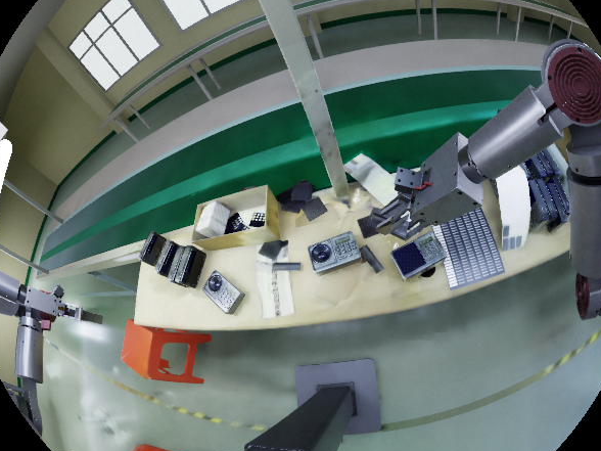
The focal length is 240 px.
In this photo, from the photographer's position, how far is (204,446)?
1.001 meters

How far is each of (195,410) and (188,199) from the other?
4.643 ft

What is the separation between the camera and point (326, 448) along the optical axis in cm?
43.4

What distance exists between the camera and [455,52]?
0.755 meters

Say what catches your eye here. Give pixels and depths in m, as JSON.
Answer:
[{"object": "white printed sheet", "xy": [277, 283], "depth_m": 0.551}, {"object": "silver radio", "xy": [336, 251], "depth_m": 0.509}, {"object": "open cardboard box", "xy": [249, 236], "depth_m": 0.575}, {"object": "white strip", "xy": [511, 218], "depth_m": 0.386}]

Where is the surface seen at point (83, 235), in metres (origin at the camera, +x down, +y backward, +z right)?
(0.080, -1.070, -1.398)

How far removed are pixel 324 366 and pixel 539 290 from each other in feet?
4.304

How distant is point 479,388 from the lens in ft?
2.494

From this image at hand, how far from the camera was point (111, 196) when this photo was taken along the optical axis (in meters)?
1.095

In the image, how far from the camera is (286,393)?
1.080 metres

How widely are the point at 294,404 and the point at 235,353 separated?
1.550ft

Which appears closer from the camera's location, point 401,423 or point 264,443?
point 264,443

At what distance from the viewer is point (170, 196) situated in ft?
2.791

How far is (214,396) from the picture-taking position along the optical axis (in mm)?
1168

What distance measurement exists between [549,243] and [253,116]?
1.109m

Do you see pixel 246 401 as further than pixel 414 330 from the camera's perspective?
Yes

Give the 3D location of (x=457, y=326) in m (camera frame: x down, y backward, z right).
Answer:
(0.531, -0.959, 0.806)
